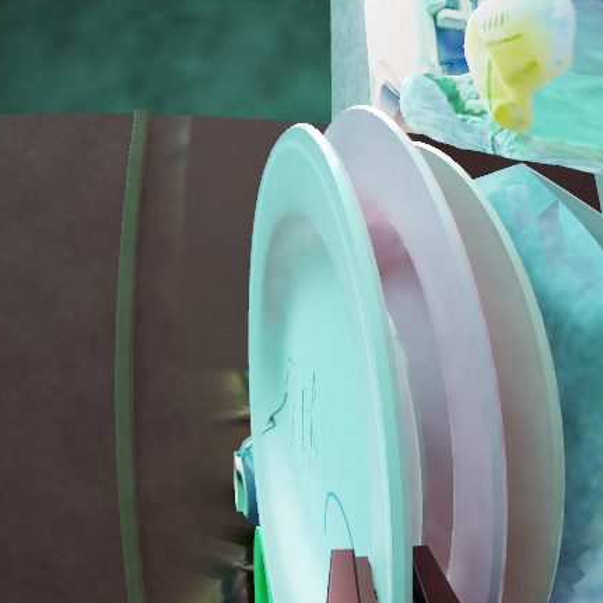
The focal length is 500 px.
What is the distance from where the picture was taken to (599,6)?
0.452 metres

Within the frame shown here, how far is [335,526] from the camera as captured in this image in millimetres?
160

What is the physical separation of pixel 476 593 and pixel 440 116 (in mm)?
831

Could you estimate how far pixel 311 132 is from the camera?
3.98 inches

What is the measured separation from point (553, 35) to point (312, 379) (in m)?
0.523

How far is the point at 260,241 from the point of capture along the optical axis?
0.811ft

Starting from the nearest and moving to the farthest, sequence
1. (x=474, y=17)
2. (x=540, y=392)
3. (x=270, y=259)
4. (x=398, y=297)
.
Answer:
(x=540, y=392) < (x=398, y=297) < (x=270, y=259) < (x=474, y=17)

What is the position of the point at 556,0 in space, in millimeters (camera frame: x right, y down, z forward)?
(300, -349, 451)

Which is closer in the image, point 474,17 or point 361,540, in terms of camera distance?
point 361,540

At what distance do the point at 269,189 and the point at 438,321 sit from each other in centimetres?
12.0

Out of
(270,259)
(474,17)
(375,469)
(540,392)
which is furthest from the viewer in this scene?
(474,17)

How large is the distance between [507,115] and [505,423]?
0.606 meters

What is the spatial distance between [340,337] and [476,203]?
0.199 ft

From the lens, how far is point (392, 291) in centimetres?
18.4

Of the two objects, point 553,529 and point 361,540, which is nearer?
point 553,529

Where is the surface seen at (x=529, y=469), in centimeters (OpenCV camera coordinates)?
(4.6, 3.5, 9.1)

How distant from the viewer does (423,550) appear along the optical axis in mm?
74

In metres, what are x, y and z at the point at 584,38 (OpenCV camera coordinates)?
(0.336, -0.307, 0.461)

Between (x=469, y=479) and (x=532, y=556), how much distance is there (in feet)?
0.090

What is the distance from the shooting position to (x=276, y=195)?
0.604 feet

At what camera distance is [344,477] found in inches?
5.79

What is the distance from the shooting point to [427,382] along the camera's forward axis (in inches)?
6.03

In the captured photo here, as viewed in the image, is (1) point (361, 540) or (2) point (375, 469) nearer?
(2) point (375, 469)
